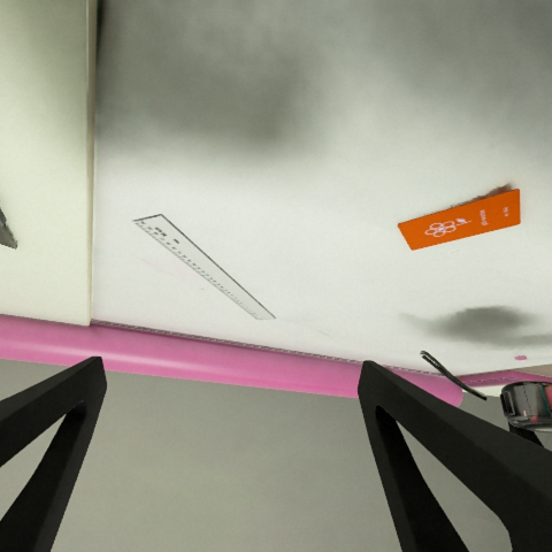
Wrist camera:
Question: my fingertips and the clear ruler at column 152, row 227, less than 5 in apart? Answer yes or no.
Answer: no

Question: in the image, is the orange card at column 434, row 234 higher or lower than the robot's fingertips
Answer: higher

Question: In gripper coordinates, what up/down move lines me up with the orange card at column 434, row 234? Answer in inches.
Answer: down 0.5 in

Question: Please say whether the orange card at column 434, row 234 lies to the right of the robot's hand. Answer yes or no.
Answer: yes

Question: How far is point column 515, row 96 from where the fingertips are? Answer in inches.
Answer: 10.4 in

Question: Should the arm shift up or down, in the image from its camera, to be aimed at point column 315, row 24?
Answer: up

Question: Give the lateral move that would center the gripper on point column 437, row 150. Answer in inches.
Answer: right 5.4 in

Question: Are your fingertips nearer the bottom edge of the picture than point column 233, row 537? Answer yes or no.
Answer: no

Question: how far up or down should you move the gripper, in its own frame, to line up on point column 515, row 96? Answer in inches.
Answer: up 3.8 in

